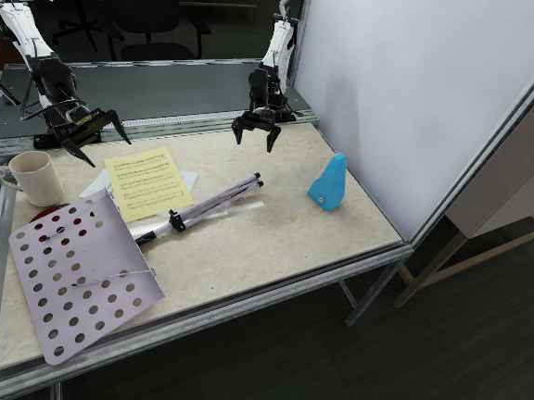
Width across the mug at (40, 172), please. Measure in inches. A rough figure will do. Answer: 5
